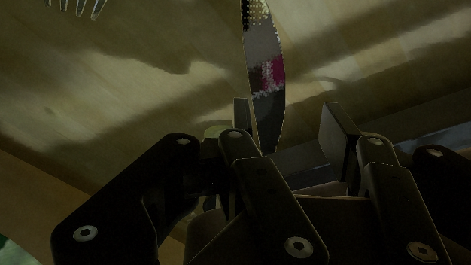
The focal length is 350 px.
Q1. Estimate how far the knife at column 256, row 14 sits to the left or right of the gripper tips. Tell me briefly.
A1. 0.6 inches to the left, roughly.

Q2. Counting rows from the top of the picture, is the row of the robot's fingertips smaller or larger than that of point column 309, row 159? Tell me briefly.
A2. The row number is smaller for the robot's fingertips.

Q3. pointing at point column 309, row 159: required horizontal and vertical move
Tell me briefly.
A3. Translate 0.9 inches to the right and 1.6 inches down.

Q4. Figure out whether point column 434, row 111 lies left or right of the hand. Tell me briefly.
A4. Should be right.

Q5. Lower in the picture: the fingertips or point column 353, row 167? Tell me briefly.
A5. Point column 353, row 167 is lower in the picture.

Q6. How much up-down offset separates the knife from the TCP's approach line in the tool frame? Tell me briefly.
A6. Approximately 1.8 inches up.

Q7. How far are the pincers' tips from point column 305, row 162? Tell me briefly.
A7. Around 2.1 inches to point column 305, row 162.

